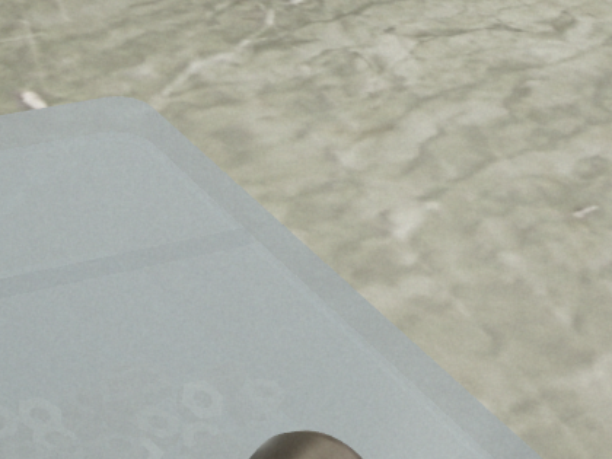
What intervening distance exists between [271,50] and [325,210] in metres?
0.071

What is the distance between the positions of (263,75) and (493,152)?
0.055 metres

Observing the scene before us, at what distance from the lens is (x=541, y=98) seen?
520 millimetres

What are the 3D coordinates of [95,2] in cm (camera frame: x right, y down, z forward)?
(-4.8, -5.2, 53.5)

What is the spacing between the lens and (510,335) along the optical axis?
0.432m

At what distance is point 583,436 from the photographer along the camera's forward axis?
406 mm

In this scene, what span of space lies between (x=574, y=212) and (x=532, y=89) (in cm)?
5.5

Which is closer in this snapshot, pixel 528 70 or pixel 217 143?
pixel 217 143

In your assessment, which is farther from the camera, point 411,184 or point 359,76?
point 359,76

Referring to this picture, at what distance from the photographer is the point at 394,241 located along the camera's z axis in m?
0.457

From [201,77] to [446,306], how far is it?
97 mm

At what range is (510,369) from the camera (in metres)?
0.422

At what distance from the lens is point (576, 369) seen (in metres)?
0.425

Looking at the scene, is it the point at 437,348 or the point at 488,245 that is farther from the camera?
the point at 488,245

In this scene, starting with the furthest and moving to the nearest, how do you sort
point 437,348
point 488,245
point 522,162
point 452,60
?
point 452,60
point 522,162
point 488,245
point 437,348

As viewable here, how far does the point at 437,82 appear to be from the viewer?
520 mm

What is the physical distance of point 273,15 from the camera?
540 millimetres

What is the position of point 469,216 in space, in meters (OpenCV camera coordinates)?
(0.033, -0.003, 0.469)

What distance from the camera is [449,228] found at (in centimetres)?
46.4

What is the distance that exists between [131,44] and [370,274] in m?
0.102

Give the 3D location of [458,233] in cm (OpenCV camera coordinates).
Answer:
(3.0, 0.1, 46.2)

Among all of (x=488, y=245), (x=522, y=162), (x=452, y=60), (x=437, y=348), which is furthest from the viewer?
(x=452, y=60)

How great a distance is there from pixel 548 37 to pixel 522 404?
15.6 cm
